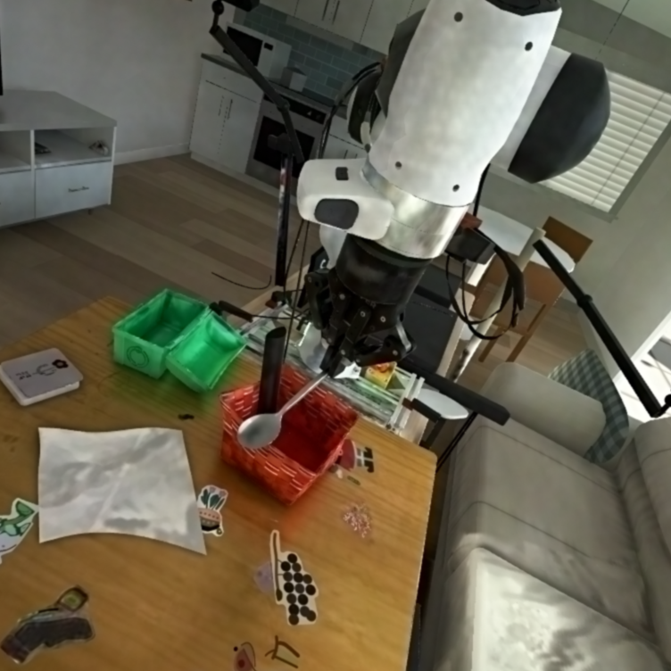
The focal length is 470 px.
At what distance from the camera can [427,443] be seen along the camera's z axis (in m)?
1.196

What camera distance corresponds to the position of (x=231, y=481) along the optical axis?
0.572 metres

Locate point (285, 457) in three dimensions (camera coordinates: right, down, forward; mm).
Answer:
(-56, 137, 526)

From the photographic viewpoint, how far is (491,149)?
0.312 metres

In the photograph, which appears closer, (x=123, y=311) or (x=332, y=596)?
(x=332, y=596)

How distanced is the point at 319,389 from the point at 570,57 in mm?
448

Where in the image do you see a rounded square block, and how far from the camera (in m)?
(44,363), 0.602 m

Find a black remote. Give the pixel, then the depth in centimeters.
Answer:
[275, 364], 59.5 centimeters

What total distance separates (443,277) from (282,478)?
1.550m

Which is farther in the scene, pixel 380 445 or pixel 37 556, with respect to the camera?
pixel 380 445

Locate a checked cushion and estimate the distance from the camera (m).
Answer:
[606, 450], 1.880 m

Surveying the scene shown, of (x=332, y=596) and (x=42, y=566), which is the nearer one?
(x=42, y=566)

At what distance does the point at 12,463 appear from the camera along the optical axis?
49.7cm

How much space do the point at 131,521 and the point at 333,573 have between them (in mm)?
225

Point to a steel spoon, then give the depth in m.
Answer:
[262,434], 0.468 m

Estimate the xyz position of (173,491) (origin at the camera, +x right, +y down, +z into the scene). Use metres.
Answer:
(-0.185, 0.178, 0.532)

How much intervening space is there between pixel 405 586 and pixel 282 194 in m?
1.188

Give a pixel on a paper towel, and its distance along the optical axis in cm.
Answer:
[136,465], 54.2 cm

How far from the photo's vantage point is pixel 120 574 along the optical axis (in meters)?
0.445

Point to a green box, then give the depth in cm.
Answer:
(157, 335), 73.9 cm

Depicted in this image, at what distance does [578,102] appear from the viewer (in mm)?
349

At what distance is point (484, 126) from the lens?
295mm

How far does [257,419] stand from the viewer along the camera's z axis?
0.475m
